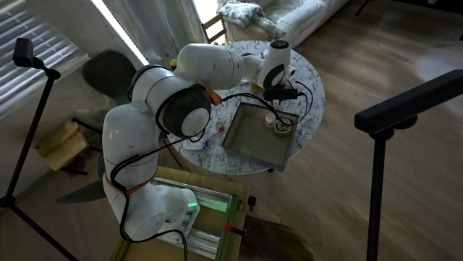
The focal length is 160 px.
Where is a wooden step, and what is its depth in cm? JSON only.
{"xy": [83, 143], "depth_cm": 165.5}
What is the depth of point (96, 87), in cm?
157.2
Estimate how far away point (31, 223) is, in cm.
63.6
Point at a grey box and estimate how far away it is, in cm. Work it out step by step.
Pixel: (257, 141)
Endpoints: (230, 125), (291, 145)
Span in pixels = sqrt((291 - 230)**2 + (145 - 125)**2) = 64 px
Actual span ~ 33.7 cm
Distance from the camera = focal length * actual span / span in pixels = 160 * 33.7 / 64 = 84.2 cm
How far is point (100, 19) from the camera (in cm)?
141.4
